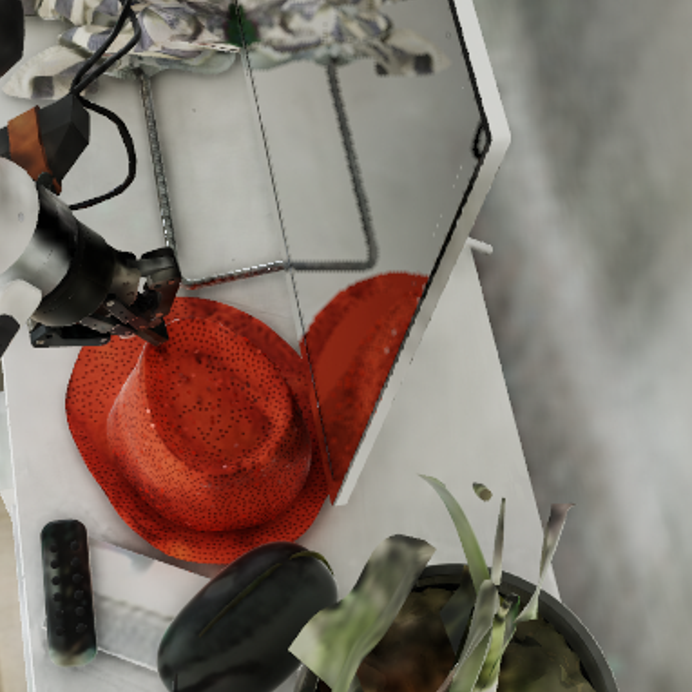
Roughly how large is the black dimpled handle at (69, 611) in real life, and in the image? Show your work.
Real size ≈ 12.2 cm
Endpoints: (64, 520), (73, 666)
Size in the image = sqrt((73 - 64)^2 + (666 - 520)^2) = 146 px
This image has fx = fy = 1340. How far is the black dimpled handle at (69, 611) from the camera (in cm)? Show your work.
Distance from the camera = focal length * real size / size in the image = 1340 * 12.2 / 146 = 112.0 cm
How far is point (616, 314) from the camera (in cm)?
120.6
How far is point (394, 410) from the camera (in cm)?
124.5
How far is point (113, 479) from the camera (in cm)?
115.8
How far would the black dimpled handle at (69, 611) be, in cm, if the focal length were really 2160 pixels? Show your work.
Distance from the camera = focal length * real size / size in the image = 2160 * 12.2 / 146 = 180.5 cm
